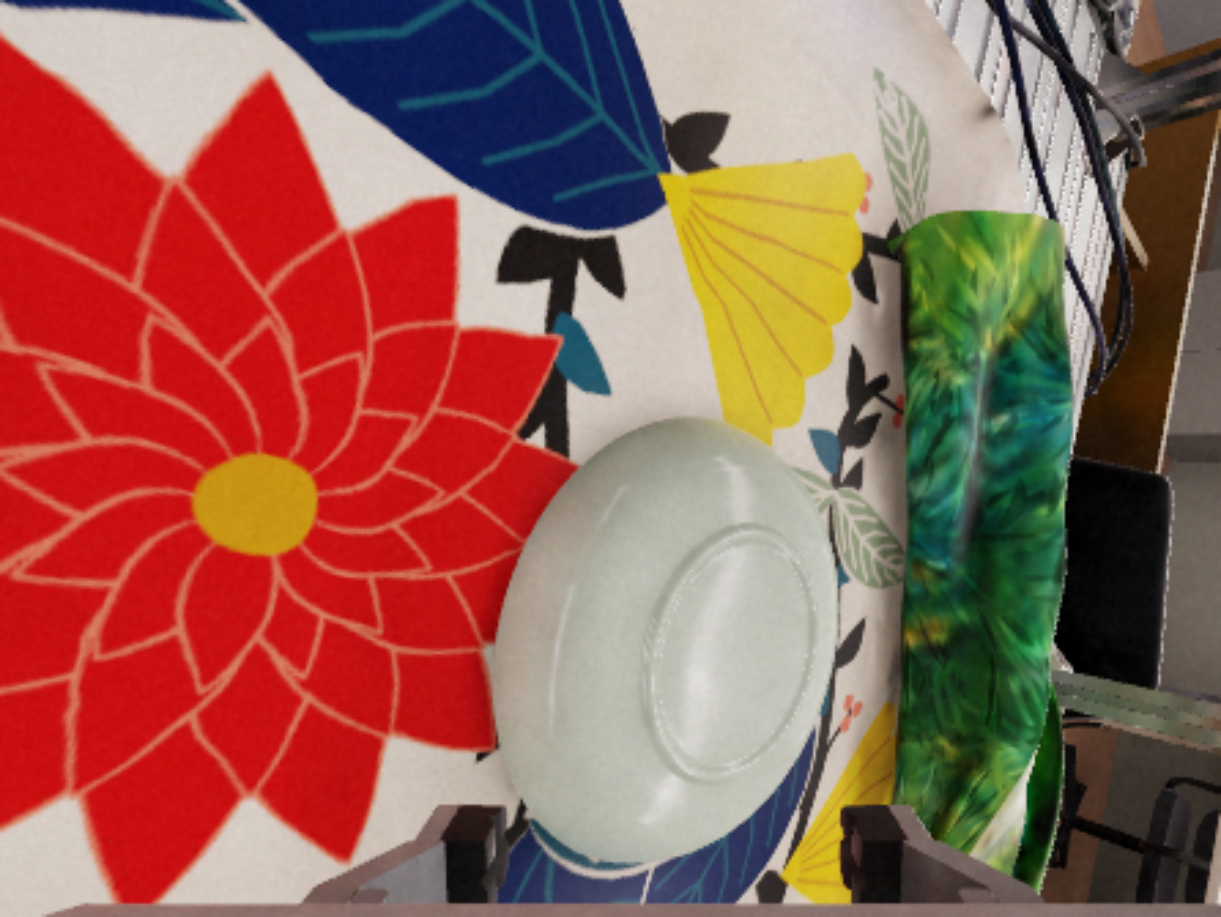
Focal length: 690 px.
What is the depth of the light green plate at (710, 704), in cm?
27.8
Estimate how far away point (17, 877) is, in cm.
16.2
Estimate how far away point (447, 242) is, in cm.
21.6
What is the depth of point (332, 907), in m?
0.104
